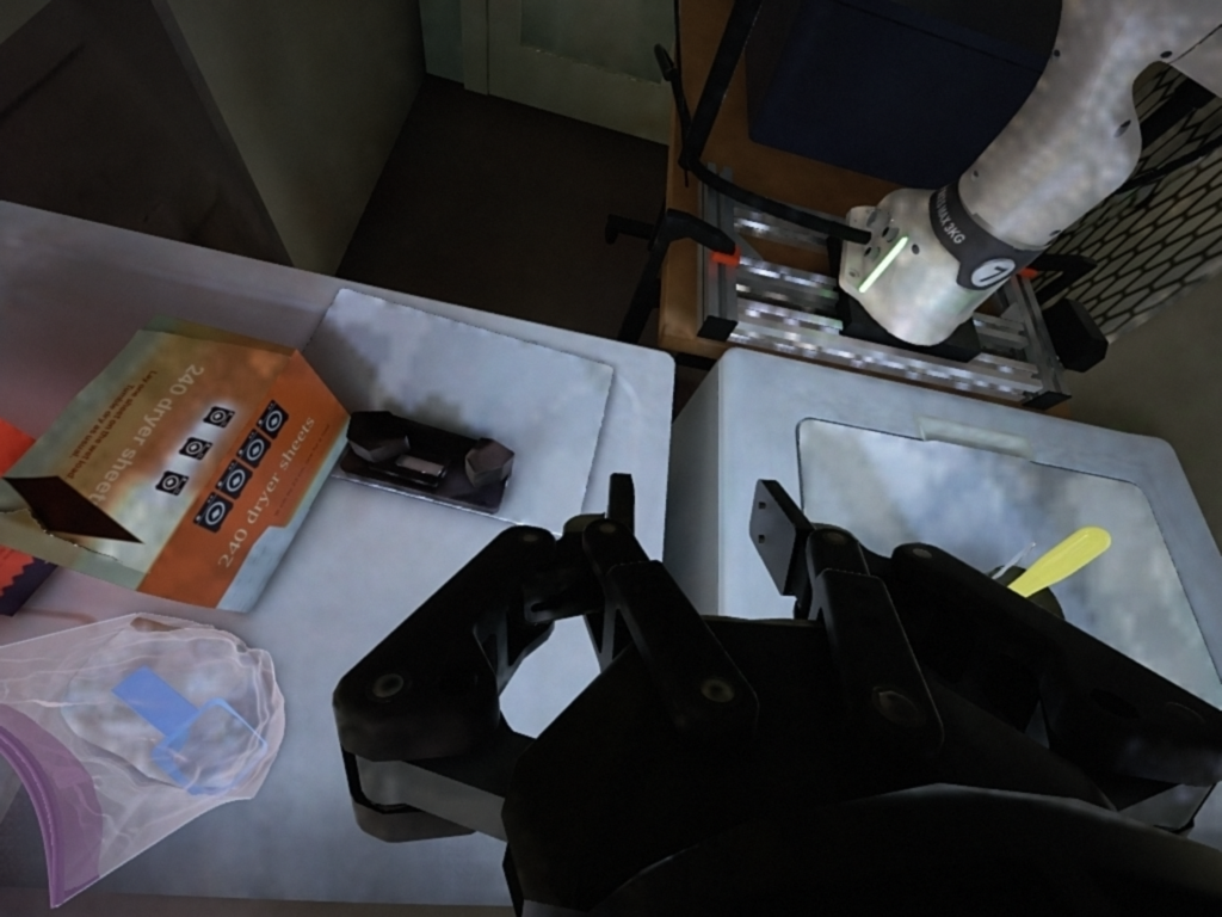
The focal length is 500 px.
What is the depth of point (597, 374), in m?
0.54
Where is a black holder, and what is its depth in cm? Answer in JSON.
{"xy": [415, 472], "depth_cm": 43.1}
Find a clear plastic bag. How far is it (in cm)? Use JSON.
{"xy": [185, 738], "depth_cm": 27.9}
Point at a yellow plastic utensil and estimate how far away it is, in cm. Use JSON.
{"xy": [1071, 561], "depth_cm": 40.6}
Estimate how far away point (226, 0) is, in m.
0.94
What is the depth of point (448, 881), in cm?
34.6
